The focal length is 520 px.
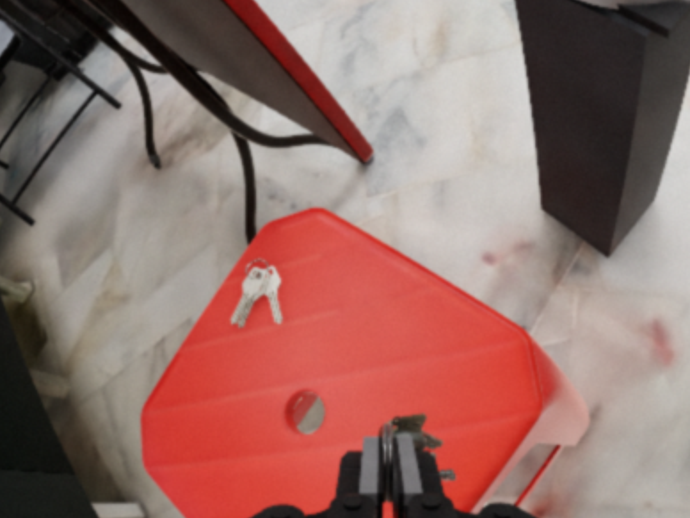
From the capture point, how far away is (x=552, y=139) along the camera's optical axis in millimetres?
611

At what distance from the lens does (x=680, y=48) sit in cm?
41.4

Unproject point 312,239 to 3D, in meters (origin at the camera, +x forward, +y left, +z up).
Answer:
(0.421, 0.027, 0.016)

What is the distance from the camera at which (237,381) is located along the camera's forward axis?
398 mm

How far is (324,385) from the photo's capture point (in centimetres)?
36.9

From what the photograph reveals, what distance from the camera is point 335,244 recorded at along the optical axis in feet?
1.347

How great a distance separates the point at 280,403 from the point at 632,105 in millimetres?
416

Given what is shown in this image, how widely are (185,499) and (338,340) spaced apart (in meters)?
0.185

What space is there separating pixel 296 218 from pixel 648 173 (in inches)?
19.01

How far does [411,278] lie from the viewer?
1.229ft

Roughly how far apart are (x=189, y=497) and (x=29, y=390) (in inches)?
24.05

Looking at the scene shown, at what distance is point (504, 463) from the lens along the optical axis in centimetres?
30.2

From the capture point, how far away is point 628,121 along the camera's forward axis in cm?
45.2

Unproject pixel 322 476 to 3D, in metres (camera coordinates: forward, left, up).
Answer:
(0.343, 0.017, -0.153)

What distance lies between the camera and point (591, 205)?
2.170 ft

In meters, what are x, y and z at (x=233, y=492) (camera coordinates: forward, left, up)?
(0.364, 0.088, -0.177)

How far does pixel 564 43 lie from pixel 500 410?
1.146ft
